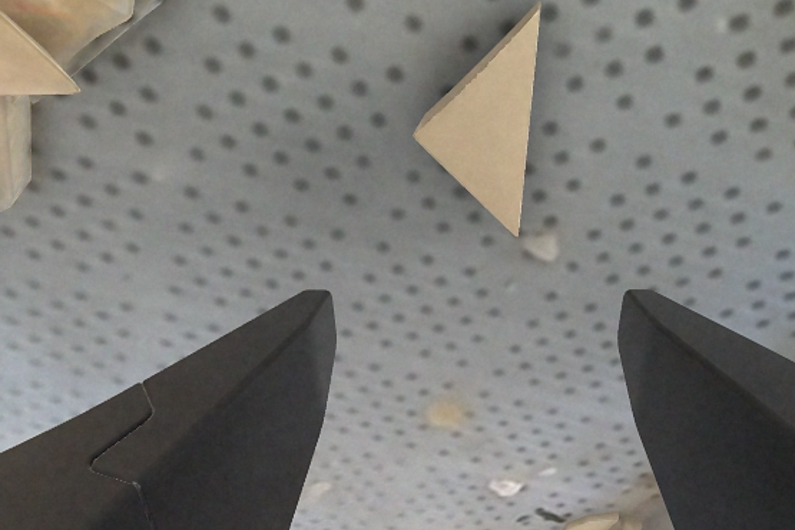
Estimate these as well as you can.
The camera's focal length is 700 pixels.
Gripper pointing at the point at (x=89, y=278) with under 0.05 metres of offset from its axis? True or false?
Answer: False.
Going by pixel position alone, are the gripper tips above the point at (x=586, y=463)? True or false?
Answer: True.
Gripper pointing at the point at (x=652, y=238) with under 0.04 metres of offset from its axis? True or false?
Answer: False.
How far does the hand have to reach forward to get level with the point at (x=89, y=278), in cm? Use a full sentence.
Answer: The approach-axis offset between the TCP and the point at (x=89, y=278) is 8.6 centimetres.
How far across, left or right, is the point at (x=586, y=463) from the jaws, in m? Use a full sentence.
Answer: Seen from the wrist camera, the point at (x=586, y=463) is offset from the fingertips by 0.048 metres to the right.
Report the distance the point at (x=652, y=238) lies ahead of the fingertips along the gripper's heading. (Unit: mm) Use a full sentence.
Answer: Only counting the approach direction, the point at (x=652, y=238) is forward of the fingertip plane by 81 millimetres.
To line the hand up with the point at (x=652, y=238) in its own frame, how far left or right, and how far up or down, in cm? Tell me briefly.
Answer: You'd move 5.2 centimetres to the right and 3.8 centimetres down.
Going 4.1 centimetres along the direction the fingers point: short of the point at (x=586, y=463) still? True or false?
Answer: True.
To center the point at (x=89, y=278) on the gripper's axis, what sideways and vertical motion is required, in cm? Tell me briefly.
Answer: Shift 11.3 centimetres to the left and 5.5 centimetres down.
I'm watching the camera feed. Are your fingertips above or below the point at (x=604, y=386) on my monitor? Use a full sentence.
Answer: In the picture, the fingertips are above the point at (x=604, y=386).
